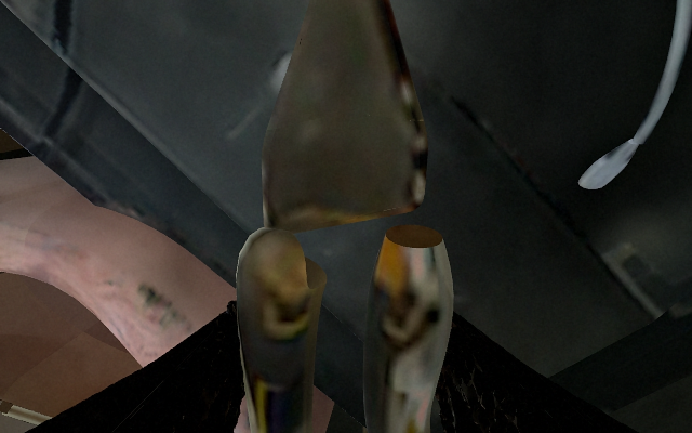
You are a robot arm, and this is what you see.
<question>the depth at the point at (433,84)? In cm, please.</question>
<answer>About 12.7 centimetres.</answer>
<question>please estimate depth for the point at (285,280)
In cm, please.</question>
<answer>About 7.1 centimetres.</answer>
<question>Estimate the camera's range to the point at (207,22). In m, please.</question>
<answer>About 0.121 metres.</answer>
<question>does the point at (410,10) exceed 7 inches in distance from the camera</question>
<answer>No.</answer>
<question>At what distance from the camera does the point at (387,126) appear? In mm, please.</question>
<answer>About 71 millimetres.</answer>
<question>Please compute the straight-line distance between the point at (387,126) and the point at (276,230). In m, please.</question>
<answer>About 0.034 metres.</answer>
